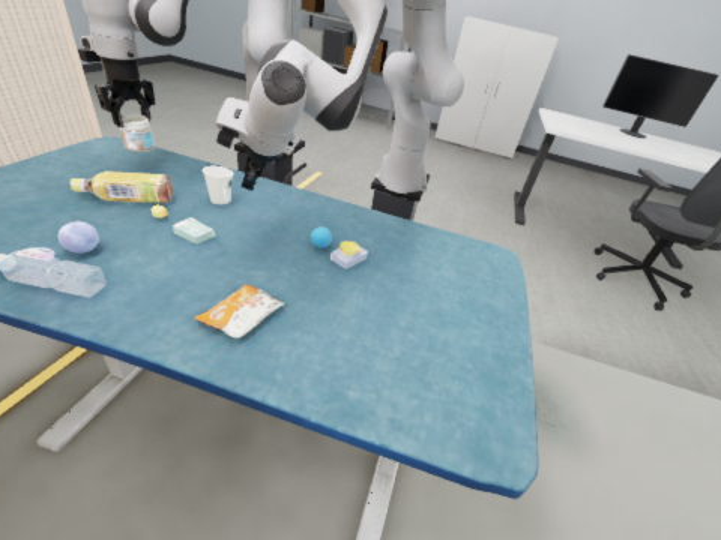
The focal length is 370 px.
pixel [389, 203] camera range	1.2 metres
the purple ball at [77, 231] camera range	0.8 metres
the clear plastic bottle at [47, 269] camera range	0.7 metres
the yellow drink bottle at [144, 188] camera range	1.0 metres
